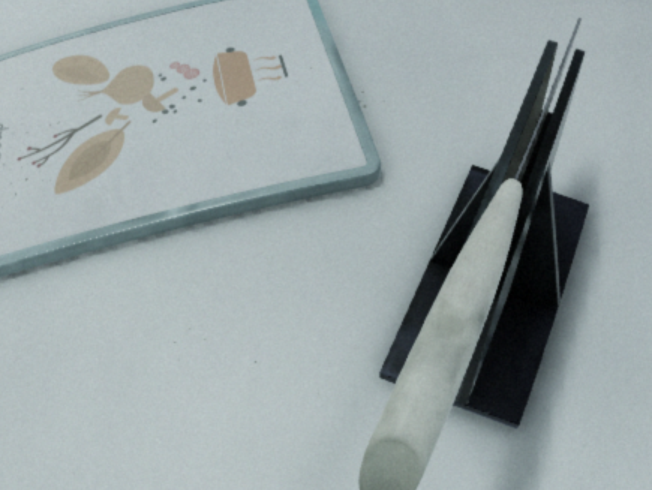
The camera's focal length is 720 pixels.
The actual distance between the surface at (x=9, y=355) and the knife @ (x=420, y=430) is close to 29.3 cm.
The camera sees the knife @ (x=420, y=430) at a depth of 20.3 cm.
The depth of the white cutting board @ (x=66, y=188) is 45.8 cm.
